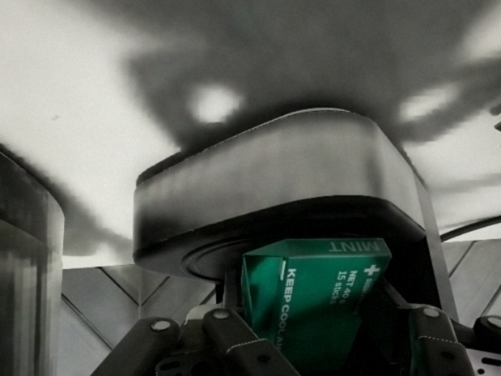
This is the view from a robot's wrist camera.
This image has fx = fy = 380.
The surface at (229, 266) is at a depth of 21.1 cm.
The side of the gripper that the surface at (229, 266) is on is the left.
